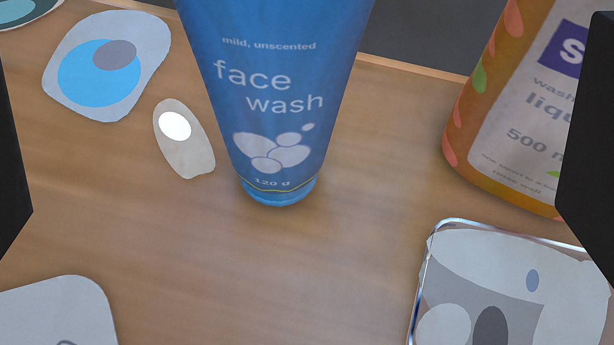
Query: Tell me the width of the sticker at pixel [185, 143] in the real world. Use millimetres. Return JSON.
Result: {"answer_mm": 23}
Query: Not the pixel distance, the real one: how far is the sticker at pixel [185, 143] from the blue sticker at pixel [124, 64], in millimetres? Return JSON.
Result: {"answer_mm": 55}
